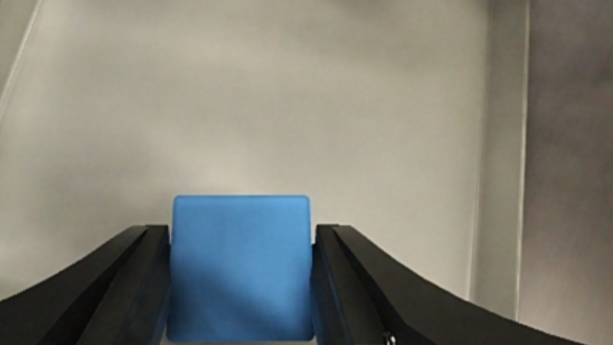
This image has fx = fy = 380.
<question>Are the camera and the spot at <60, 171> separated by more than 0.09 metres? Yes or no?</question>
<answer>yes</answer>
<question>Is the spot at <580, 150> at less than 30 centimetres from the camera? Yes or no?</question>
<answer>yes</answer>
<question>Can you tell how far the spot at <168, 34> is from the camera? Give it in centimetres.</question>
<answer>18.9 centimetres</answer>
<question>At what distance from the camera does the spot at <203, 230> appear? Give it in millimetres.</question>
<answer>99 millimetres</answer>
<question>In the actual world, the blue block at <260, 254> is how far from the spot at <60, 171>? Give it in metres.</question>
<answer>0.124 metres</answer>
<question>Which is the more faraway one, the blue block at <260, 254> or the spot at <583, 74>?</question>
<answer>the spot at <583, 74></answer>
